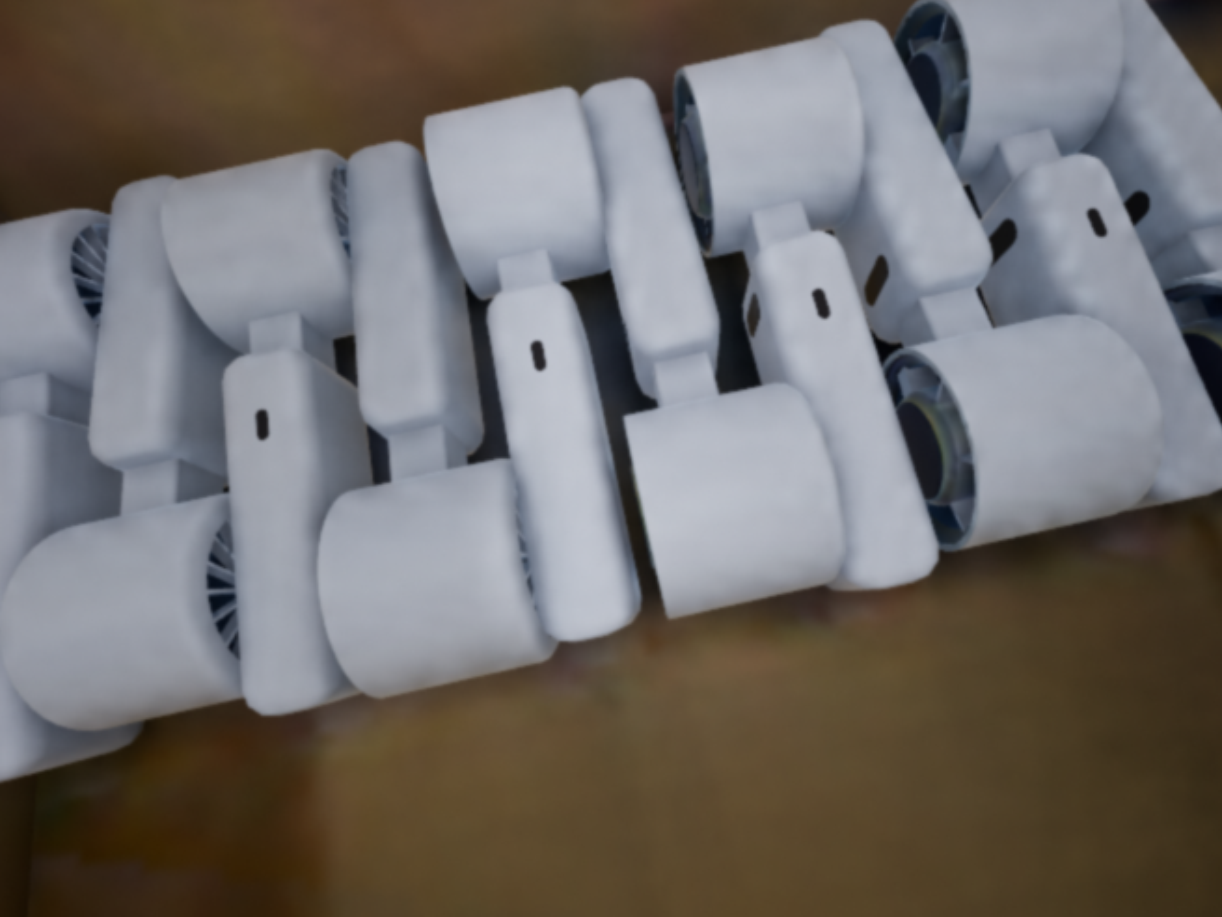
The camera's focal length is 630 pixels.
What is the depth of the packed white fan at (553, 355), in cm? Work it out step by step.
True span ≈ 15.2 cm
Edges: (497, 100), (615, 631)
Span in the image = √((615 − 497)² + (631 − 100)²) = 544 px
Distance from the camera = focal length × true span ÷ span in the image = 630 × 15.2 ÷ 544 = 17.6 cm
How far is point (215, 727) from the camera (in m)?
0.195
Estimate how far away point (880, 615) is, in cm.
18.9
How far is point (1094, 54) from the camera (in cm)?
17.8
